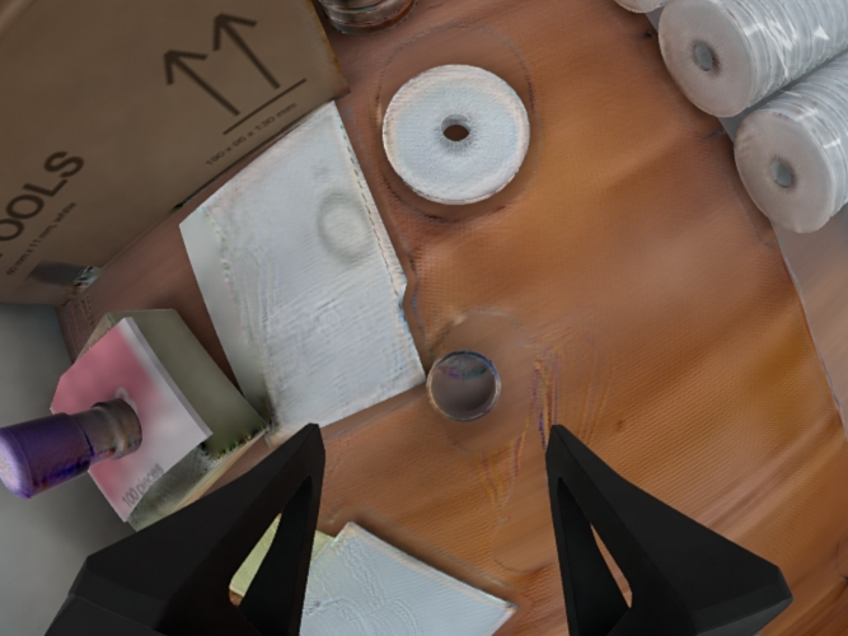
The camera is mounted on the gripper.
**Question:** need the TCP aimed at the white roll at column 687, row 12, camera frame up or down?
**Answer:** up

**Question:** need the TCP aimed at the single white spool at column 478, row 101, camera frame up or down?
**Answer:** up

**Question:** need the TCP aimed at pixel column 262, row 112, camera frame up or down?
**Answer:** up

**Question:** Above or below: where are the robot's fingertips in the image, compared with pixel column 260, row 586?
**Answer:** above

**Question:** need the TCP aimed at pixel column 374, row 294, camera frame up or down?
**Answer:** up

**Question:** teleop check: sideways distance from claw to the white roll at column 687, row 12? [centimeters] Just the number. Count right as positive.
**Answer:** 9.9

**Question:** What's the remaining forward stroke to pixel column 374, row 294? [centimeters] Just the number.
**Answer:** 6.4

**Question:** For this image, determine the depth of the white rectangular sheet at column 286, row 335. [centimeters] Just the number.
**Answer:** 17.0

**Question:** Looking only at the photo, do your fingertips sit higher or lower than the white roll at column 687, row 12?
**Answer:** lower

